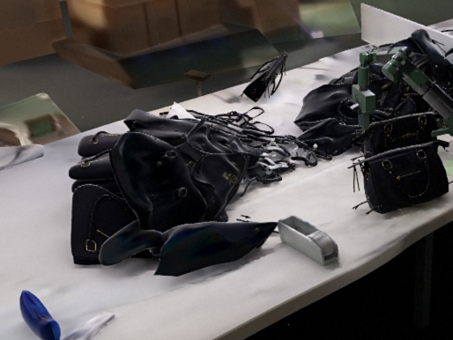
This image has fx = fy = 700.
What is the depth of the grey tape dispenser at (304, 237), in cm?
241.2
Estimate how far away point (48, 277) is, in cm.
236.3
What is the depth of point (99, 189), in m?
2.478
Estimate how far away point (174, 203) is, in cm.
248.5
